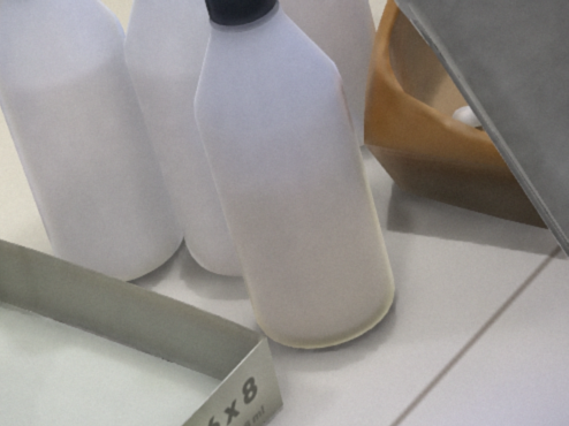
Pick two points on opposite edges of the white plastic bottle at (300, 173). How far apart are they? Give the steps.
True size ≈ 5.1 cm
Endpoints: (219, 196), (362, 157)
Apparent size = √((362 − 219)² + (196 − 157)²) = 148 px
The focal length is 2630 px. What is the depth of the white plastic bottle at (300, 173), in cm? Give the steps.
Distance from the camera = focal length × true size / apparent size = 2630 × 5.1 / 148 = 90.6 cm
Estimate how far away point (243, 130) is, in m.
0.87
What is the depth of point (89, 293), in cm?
95.5
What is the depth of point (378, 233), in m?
0.92
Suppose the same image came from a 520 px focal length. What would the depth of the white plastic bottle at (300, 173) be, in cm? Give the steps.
Distance from the camera = focal length × true size / apparent size = 520 × 5.1 / 148 = 17.9 cm
